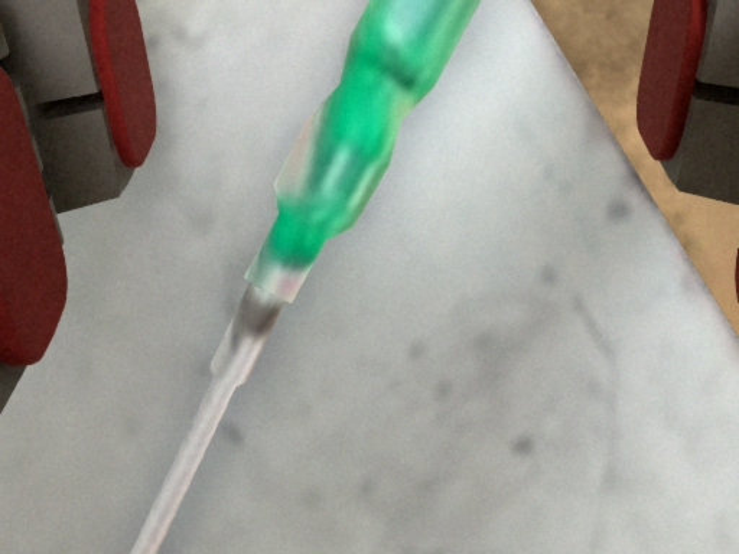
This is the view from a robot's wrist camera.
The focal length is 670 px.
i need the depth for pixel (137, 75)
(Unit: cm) 13 cm.
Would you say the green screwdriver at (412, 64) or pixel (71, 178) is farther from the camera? The green screwdriver at (412, 64).
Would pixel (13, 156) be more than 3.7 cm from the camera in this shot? Yes.
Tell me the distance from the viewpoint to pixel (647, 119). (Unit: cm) 13 cm.
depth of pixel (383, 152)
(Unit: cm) 14 cm.
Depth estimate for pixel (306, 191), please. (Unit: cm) 14 cm.
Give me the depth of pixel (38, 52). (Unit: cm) 10 cm.
